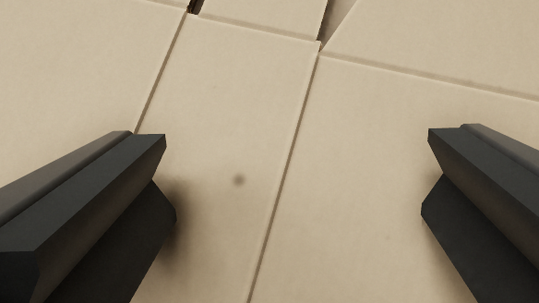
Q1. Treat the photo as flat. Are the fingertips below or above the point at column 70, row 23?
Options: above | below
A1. below

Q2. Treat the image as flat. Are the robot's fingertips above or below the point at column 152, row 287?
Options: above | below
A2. above

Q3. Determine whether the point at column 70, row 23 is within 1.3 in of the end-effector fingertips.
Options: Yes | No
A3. No

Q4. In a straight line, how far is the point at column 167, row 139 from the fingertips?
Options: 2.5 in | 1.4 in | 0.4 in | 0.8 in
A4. 1.4 in

